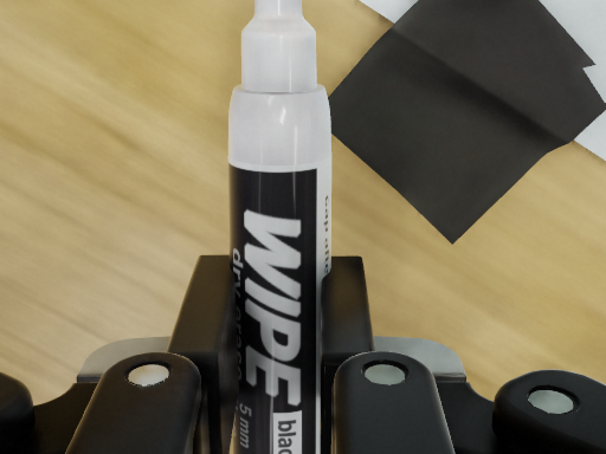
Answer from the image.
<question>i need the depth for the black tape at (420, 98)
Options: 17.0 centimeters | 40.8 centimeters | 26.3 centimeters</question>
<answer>17.0 centimeters</answer>
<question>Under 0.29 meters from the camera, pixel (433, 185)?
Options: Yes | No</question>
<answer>Yes</answer>
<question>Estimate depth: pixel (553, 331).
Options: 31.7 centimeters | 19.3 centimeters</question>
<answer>19.3 centimeters</answer>
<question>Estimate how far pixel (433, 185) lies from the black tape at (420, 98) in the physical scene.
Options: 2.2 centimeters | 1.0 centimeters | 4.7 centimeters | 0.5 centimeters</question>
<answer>2.2 centimeters</answer>
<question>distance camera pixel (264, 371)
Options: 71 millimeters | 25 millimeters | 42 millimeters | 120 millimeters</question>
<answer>120 millimeters</answer>
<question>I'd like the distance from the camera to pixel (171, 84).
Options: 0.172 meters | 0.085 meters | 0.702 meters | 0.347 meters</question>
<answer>0.172 meters</answer>
